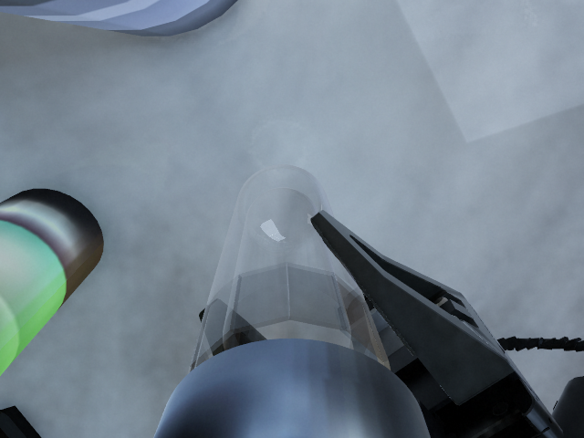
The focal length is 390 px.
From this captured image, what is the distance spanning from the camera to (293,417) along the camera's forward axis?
0.222 feet

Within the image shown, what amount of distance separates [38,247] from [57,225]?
0.89 inches

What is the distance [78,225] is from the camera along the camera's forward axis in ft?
0.765

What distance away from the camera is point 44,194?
0.235 meters

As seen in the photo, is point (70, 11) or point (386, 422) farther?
point (70, 11)

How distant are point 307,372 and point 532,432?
0.292 feet

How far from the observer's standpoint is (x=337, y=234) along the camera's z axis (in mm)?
144

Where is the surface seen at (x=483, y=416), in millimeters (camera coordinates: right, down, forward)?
(63, 65, 130)

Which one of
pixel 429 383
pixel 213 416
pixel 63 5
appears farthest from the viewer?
pixel 429 383

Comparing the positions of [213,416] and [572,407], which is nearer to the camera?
[213,416]

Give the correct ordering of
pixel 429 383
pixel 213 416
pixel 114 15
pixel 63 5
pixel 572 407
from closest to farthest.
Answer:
pixel 213 416 → pixel 63 5 → pixel 114 15 → pixel 429 383 → pixel 572 407

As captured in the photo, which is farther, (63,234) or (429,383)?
(63,234)

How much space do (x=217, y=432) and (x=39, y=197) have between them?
21.7cm

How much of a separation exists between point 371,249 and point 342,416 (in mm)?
98

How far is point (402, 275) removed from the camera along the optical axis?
164 millimetres

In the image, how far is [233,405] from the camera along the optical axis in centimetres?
7.2

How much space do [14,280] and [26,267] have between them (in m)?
0.010

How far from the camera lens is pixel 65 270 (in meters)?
0.211

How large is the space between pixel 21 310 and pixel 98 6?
0.136 m

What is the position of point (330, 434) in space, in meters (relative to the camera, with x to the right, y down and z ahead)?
(0.006, 0.036, 0.065)

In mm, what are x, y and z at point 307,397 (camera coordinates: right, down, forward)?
(3, 33, 72)

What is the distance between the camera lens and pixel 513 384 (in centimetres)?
13.1

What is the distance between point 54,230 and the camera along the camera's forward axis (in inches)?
8.42
